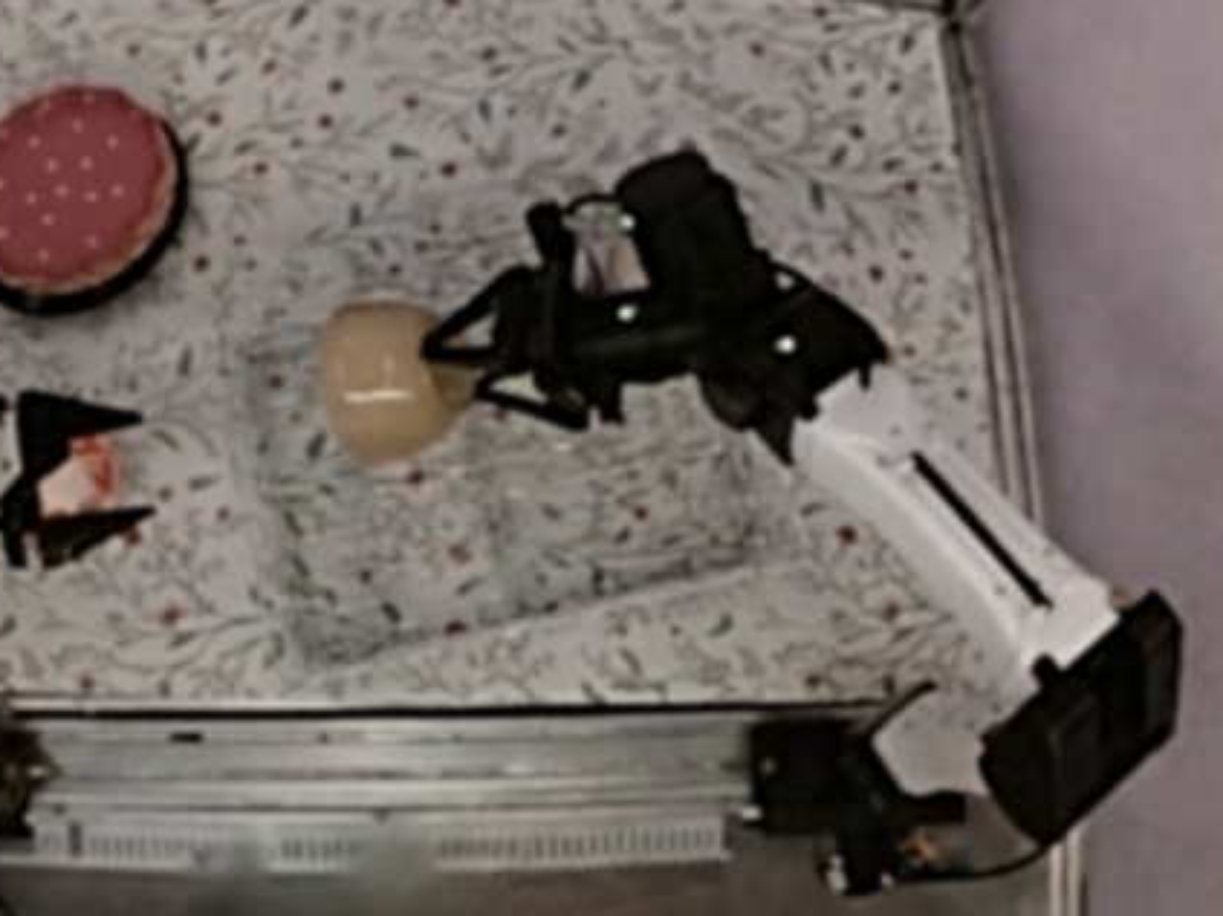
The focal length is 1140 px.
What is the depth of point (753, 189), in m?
0.99
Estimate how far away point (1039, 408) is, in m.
1.03
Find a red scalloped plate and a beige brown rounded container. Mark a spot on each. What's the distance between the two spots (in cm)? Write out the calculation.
Red scalloped plate: at (50, 186), depth ≈ 89.1 cm
Beige brown rounded container: at (383, 345), depth ≈ 68.8 cm
Gap across the image ≈ 39.7 cm
Depth gap = 89.1 - 68.8 = 20.3 cm
Straight-line distance = √(gap across the image² + depth gap²) = √(39.7² + 20.3²) = 44.6 cm
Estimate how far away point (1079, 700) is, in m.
0.47
